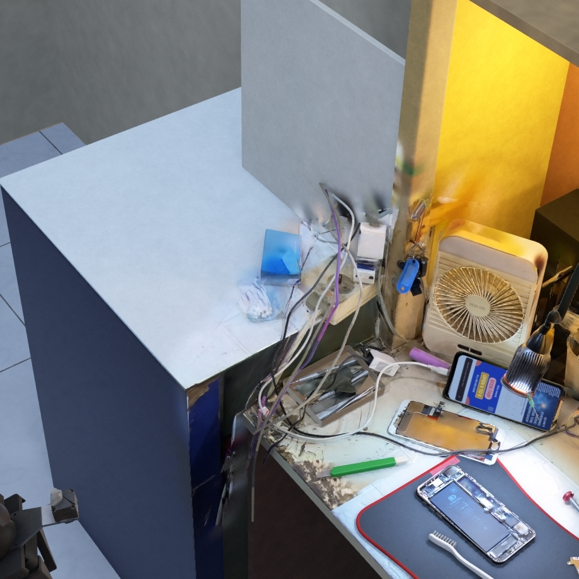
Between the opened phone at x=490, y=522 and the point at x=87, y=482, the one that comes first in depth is the opened phone at x=490, y=522.
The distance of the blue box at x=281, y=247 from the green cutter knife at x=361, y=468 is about 0.4 m.
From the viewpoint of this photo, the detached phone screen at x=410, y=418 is 1.7 m away.
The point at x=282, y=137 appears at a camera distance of 1.9 m.
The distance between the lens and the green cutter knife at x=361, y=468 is 1.7 m.
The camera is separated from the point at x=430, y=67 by 1.5 m.
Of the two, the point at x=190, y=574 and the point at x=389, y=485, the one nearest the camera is the point at x=389, y=485.
